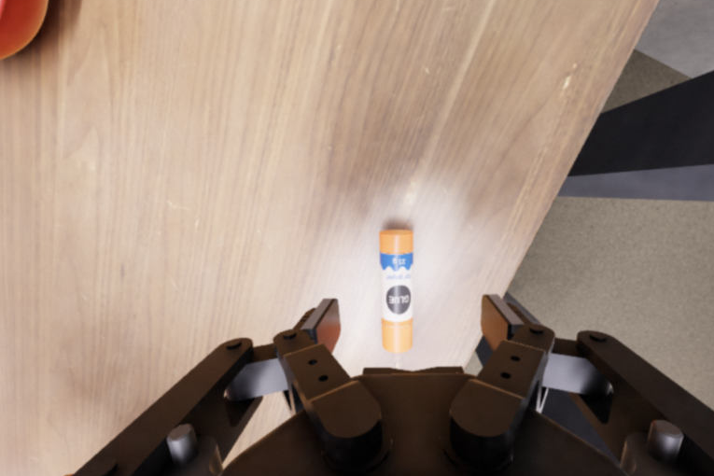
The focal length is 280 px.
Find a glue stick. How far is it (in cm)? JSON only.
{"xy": [390, 263], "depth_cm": 22.2}
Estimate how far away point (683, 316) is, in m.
1.199
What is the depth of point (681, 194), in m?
0.490
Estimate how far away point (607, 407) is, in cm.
9.2
